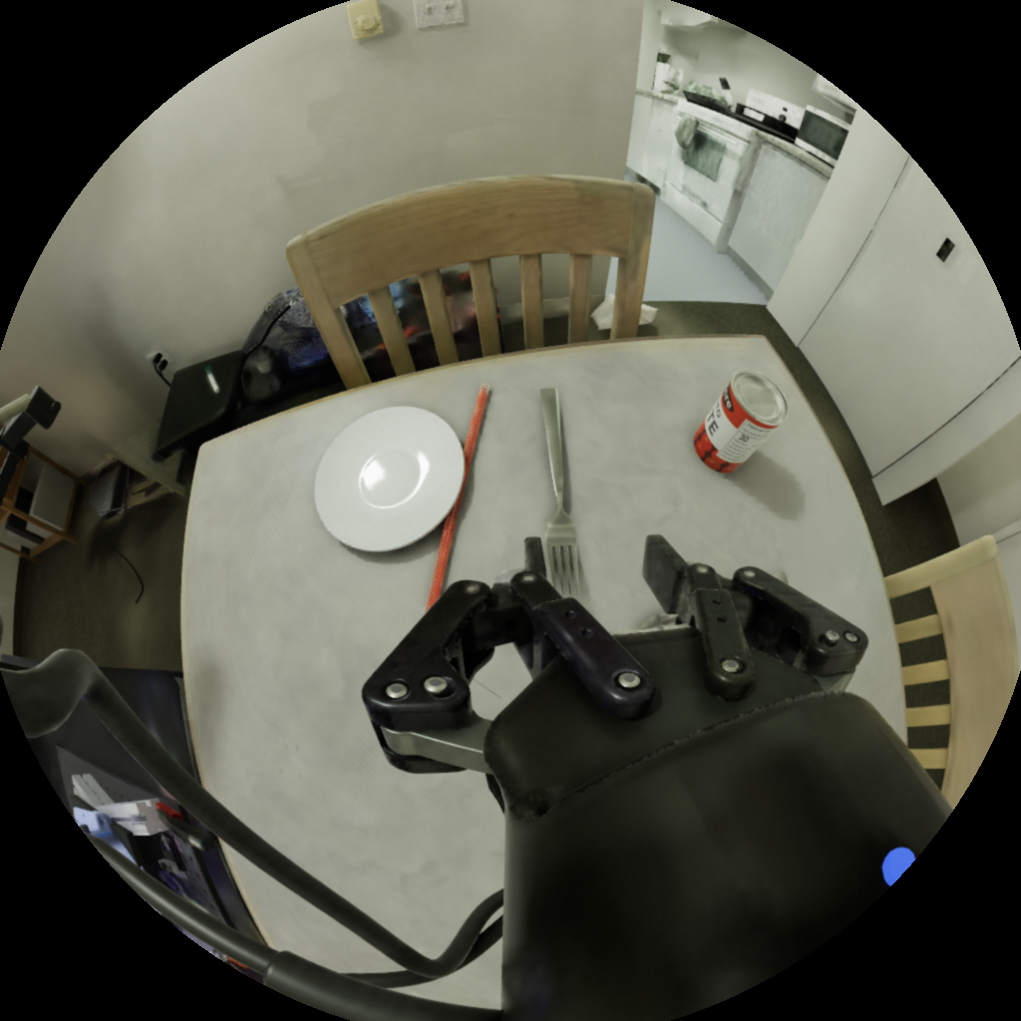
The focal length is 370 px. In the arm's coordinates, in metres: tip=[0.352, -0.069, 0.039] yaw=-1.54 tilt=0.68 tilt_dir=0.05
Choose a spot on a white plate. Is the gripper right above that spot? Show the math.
White plate: pixel (387, 484)
Spot straight below the gripper: (568, 584)
Error right in the image ≈ -0.145 m
Error up in the image ≈ 0.090 m
Image right, in the arm's axes = (cos(yaw), sin(yaw)) = (cos(-1.54), sin(-1.54)) = (0.031, -1.000)
Image up, in the arm's axes = (-sin(yaw), cos(yaw)) = (1.000, 0.031)
Move = error right × image right + error up × image up = -0.145 × (0.031, -1.000) + 0.090 × (1.000, 0.031) = (0.086, 0.148) m
New position = tip + move = (0.352, -0.069) + (0.086, 0.148) = (0.438, 0.079) m
Length of the move = √(0.086² + 0.148²) = 0.171 m
Lined up (within 0.02 m)? 0.171 ≥ 0.02, so no
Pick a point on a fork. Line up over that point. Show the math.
Fork: pixel (564, 527)
Spot straight below the gripper: (568, 584)
Error right in the image ≈ 0.001 m
Error up in the image ≈ 0.047 m
Image right, in the arm's axes = (cos(yaw), sin(yaw)) = (cos(-1.54), sin(-1.54)) = (0.031, -1.000)
Image up, in the arm's axes = (-sin(yaw), cos(yaw)) = (1.000, 0.031)
Move = error right × image right + error up × image up = 0.001 × (0.031, -1.000) + 0.047 × (1.000, 0.031) = (0.047, 0.000) m
New position = tip + move = (0.352, -0.069) + (0.047, 0.000) = (0.399, -0.069) m
Length of the move = √(0.047² + 0.000²) = 0.047 m
Lined up before moving (within 0.02 m)? 0.047 ≥ 0.02, so no
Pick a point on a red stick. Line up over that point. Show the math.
Red stick: pixel (436, 582)
Spot straight below the gripper: (568, 584)
Error right in the image ≈ -0.098 m
Error up in the image ≈ 0.005 m
Image right, in the arm's axes = (cos(yaw), sin(yaw)) = (cos(-1.54), sin(-1.54)) = (0.031, -1.000)
Image up, in the arm's axes = (-sin(yaw), cos(yaw)) = (1.000, 0.031)
Move = error right × image right + error up × image up = -0.098 × (0.031, -1.000) + 0.005 × (1.000, 0.031) = (0.002, 0.098) m
New position = tip + move = (0.352, -0.069) + (0.002, 0.098) = (0.354, 0.029) m
Length of the move = √(0.002² + 0.098²) = 0.098 m
Lined up before moving (within 0.02 m)? 0.098 ≥ 0.02, so no
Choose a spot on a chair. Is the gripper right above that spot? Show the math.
Chair: pixel (618, 211)
Spot straight below the gripper: (568, 584)
Error right in the image ≈ 0.091 m
Error up in the image ≈ 0.390 m
Image right, in the arm's axes = (cos(yaw), sin(yaw)) = (cos(-1.54), sin(-1.54)) = (0.031, -1.000)
Image up, in the arm's axes = (-sin(yaw), cos(yaw)) = (1.000, 0.031)
Move = error right × image right + error up × image up = 0.091 × (0.031, -1.000) + 0.390 × (1.000, 0.031) = (0.393, -0.079) m
New position = tip + move = (0.352, -0.069) + (0.393, -0.079) = (0.745, -0.148) m
Length of the move = √(0.393² + (-0.079)²) = 0.401 m
Lined up (within 0.02 m)? 0.401 ≥ 0.02, so no
